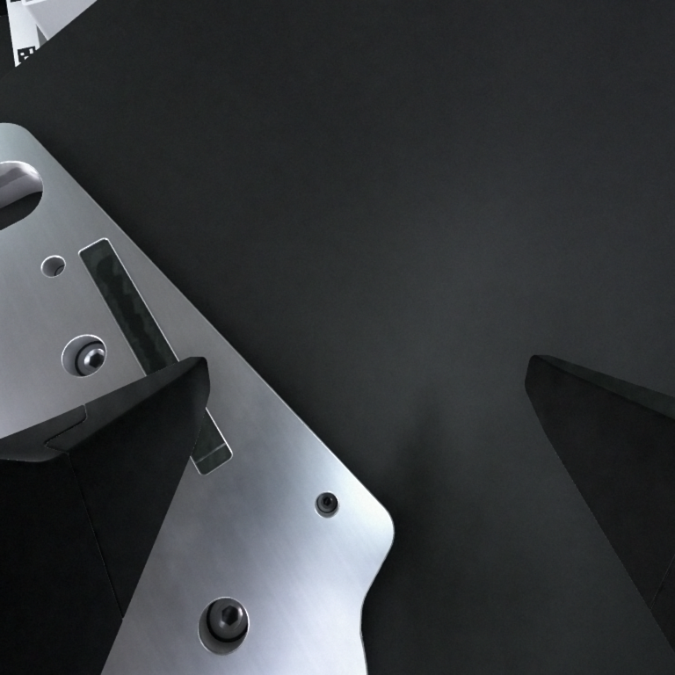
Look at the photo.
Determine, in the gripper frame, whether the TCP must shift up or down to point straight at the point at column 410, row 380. The gripper should go down.
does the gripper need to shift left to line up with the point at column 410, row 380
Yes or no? no
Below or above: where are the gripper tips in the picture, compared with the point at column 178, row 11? In the picture, the gripper tips are below the point at column 178, row 11.
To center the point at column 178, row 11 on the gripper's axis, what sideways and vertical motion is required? The gripper should go 3 inches to the left and 5 inches up.
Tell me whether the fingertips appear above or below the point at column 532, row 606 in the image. The fingertips appear above the point at column 532, row 606 in the image.
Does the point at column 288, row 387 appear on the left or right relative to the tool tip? I'd say left.
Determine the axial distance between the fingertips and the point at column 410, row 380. Something like 2 inches.
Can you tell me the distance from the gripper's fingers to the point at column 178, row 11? The point at column 178, row 11 is 9 inches away.
